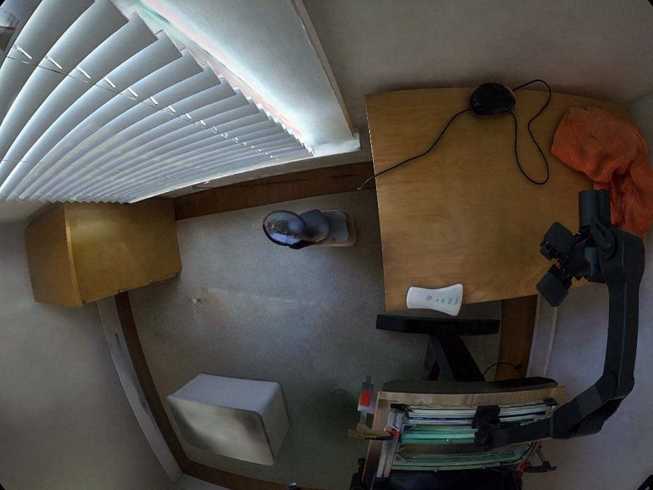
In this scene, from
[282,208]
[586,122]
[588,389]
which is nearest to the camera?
[588,389]

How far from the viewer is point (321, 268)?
54.76 inches

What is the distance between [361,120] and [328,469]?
83.49 inches

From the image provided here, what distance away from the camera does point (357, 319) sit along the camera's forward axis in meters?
1.380

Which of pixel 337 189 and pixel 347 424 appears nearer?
pixel 337 189

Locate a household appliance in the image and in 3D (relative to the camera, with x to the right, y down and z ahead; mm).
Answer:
(331, 231), at (23, -55, 1175)

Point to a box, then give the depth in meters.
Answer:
(234, 423), 1.207 meters

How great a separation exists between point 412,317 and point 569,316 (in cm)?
77.6

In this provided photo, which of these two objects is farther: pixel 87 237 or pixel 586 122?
pixel 87 237

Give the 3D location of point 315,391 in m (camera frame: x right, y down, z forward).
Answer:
(-0.065, 0.856, 1.476)

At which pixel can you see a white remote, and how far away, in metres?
[449,302], 0.530 metres

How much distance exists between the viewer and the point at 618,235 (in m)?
0.222

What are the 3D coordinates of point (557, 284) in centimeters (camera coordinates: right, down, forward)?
(42.6, 7.2, 38.6)

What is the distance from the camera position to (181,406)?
1281 mm

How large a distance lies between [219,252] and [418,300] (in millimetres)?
1248

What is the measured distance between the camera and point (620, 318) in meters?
0.204

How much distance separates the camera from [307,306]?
142.8cm

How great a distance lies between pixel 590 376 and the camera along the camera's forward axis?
0.673 m

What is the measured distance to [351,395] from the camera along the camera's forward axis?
143.4 centimetres

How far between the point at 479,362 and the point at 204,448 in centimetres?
171.9
